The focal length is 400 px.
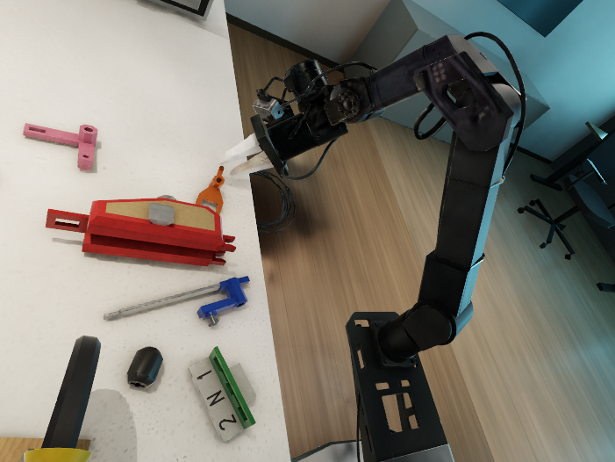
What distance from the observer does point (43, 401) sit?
0.42m

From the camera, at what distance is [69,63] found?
68.4cm

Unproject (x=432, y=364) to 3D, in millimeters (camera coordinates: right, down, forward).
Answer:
(615, 646, 1915)

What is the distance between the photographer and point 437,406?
1782mm

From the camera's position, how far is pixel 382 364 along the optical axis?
2.172ft

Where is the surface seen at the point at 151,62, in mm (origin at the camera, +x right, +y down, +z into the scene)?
(-290, -316, 785)

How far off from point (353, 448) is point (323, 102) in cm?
104.5

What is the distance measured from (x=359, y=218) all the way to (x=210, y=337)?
1788 millimetres

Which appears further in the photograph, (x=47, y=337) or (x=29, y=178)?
(x=29, y=178)

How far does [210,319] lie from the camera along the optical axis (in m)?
0.54

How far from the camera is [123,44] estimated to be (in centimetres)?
77.5

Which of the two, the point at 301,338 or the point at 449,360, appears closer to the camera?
the point at 301,338

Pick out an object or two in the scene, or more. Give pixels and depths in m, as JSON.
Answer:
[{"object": "gear shift gate", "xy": [232, 408], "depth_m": 0.489}]

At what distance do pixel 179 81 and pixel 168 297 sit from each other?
18.30 inches

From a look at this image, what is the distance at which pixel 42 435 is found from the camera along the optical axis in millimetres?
404

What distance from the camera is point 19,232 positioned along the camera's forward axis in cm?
49.9

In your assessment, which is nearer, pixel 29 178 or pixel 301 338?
pixel 29 178

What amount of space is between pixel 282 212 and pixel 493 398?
1.42m
